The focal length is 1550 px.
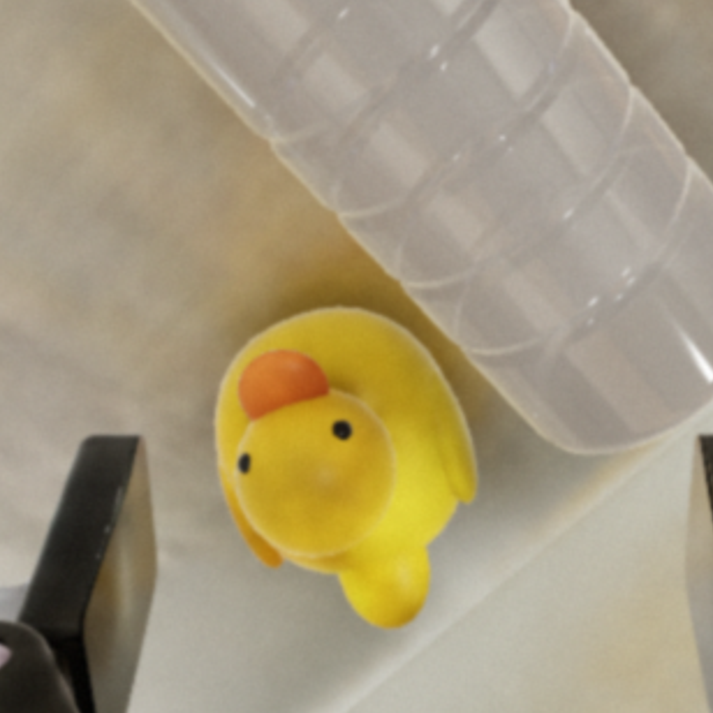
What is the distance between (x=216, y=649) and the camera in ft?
1.57

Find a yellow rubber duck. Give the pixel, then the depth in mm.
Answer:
[397, 452], 381 mm

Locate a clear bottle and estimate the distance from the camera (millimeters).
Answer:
(515, 160), 306 millimeters

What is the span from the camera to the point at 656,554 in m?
0.39

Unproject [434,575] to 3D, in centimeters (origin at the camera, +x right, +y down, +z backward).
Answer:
(2.3, 6.4, -45.5)

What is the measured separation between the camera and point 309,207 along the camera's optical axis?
38.9cm

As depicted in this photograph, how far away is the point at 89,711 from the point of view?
158 millimetres

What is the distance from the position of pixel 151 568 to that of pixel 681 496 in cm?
23.3

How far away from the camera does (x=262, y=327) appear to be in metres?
0.41

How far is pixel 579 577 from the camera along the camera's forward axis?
0.41 m

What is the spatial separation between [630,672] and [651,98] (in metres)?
0.14

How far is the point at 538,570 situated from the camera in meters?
0.43

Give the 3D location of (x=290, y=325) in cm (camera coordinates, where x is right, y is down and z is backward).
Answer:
(-1.6, -0.8, -38.8)

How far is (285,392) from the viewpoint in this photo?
1.175 ft
